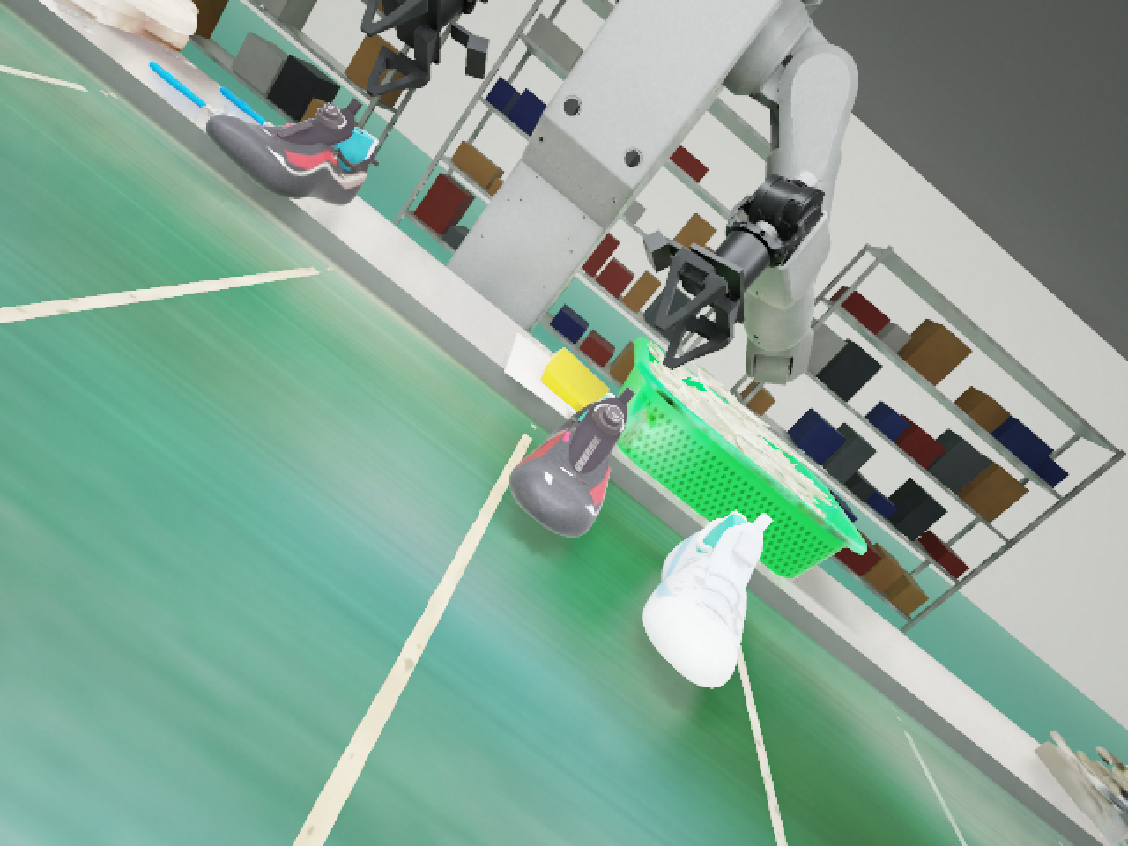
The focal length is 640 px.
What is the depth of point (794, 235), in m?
0.719
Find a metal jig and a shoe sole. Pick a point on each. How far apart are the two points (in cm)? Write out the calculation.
Metal jig: at (1102, 794), depth ~ 95.0 cm
Shoe sole: at (133, 25), depth ~ 87.6 cm
Difference in the image plane ~ 178.0 cm
Depth difference = 95.0 - 87.6 = 7.4 cm
Total distance = sqrt(difference in the image plane**2 + depth difference**2) = sqrt(178.0**2 + 7.4**2) = 178.2 cm
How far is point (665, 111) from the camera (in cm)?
95.1
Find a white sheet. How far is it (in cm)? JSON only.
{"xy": [527, 362], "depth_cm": 89.2}
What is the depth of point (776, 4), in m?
0.896
